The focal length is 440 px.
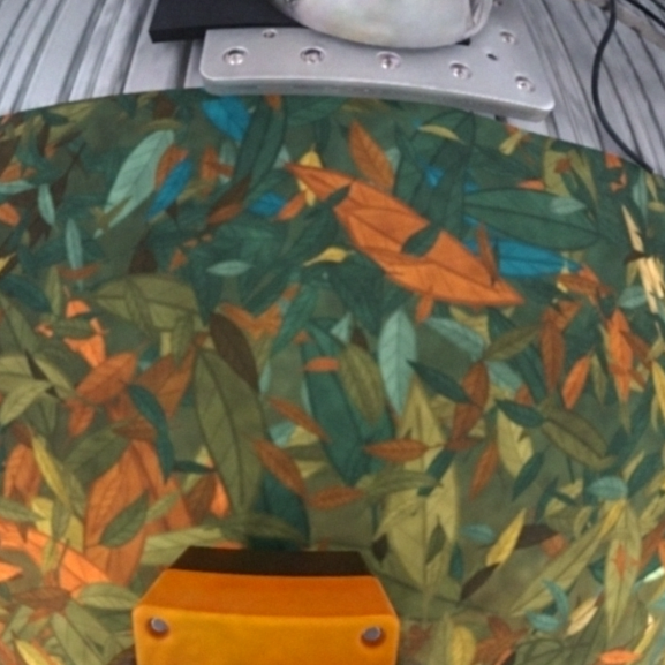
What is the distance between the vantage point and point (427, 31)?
212mm

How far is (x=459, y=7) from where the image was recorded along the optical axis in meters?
0.203

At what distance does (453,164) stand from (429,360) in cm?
11.2

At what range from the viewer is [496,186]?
0.232 metres

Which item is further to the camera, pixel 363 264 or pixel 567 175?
pixel 567 175

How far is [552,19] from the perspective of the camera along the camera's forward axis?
275mm

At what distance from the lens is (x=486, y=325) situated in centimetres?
21.5

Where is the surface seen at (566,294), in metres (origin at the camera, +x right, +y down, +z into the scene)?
(0.132, -0.022, 0.224)

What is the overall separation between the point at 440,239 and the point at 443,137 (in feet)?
0.213

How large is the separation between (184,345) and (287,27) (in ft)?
0.654

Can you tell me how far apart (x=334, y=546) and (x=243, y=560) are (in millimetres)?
58

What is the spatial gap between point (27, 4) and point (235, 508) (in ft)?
1.419

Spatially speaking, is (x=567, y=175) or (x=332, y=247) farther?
(x=567, y=175)

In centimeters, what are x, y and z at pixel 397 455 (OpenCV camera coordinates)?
(3.1, 5.7, 19.8)

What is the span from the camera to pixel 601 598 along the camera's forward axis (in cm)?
19.5

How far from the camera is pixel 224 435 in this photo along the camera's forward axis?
0.194 metres

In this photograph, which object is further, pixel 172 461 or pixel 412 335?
pixel 412 335

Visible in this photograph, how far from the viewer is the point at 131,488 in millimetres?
185

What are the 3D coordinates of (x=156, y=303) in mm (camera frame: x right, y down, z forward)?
(-85, -14, 202)

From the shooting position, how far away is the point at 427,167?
0.228 meters

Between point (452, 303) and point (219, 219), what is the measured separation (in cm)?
12.4
